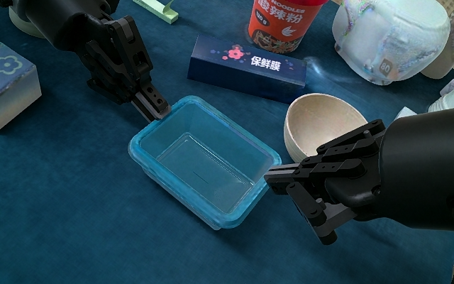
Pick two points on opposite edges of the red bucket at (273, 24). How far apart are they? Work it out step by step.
Real size ≈ 9.2 cm
Opposite edges: (249, 23), (306, 29)
Apparent size = sqrt((306 - 249)^2 + (29 - 23)^2) = 57 px
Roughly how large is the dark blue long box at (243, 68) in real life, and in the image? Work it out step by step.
Real size ≈ 16.1 cm
Opposite edges: (190, 55), (304, 84)
Apparent size = sqrt((304 - 190)^2 + (84 - 55)^2) = 118 px
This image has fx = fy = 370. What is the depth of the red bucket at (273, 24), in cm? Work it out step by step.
Depth = focal length * real size / apparent size = 370 * 9.2 / 57 = 59.7 cm
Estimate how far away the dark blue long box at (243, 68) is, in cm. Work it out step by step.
Depth = focal length * real size / apparent size = 370 * 16.1 / 118 = 50.5 cm
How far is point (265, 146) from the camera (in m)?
0.418
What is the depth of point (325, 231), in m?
0.247
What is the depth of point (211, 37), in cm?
52.8
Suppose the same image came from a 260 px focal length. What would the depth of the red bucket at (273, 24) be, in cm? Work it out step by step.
Depth = focal length * real size / apparent size = 260 * 9.2 / 57 = 42.0 cm
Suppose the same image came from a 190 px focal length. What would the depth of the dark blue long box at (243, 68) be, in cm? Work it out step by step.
Depth = focal length * real size / apparent size = 190 * 16.1 / 118 = 25.9 cm
